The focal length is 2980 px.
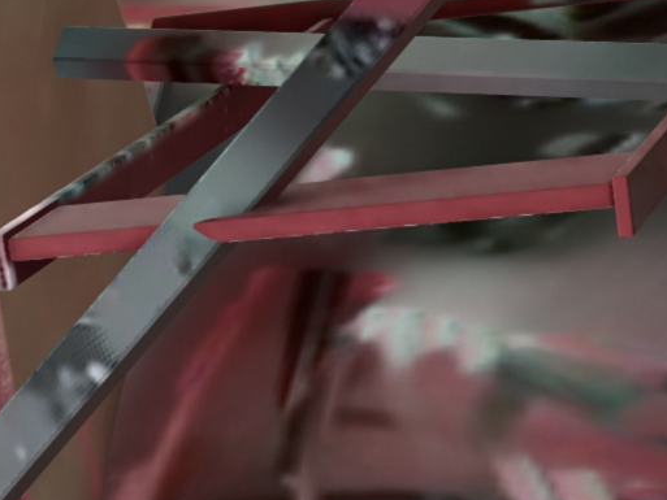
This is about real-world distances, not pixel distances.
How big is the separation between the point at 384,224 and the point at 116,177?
0.21 meters

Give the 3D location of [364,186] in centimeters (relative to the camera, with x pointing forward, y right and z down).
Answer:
(129.7, 1.4, -2.8)

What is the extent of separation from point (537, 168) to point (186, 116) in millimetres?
296

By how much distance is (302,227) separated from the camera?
127.0 centimetres

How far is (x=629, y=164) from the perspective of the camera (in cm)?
123.9

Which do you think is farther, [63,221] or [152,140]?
[152,140]

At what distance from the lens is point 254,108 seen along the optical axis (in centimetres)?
161.4

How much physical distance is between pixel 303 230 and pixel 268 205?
0.092 feet

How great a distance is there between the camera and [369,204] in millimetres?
1261

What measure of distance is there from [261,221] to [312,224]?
0.02 meters

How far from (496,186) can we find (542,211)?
0.091 ft

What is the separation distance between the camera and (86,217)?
1.33 metres

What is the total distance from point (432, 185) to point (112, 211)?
6.01 inches

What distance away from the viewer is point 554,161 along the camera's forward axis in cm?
128.2

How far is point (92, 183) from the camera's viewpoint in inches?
55.32

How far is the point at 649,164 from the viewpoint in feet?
4.12

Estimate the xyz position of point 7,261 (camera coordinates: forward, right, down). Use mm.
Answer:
(1314, -144, 5)

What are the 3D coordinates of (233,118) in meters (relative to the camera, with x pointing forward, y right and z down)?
(1.583, -0.053, -0.070)

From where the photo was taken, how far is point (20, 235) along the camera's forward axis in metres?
1.32
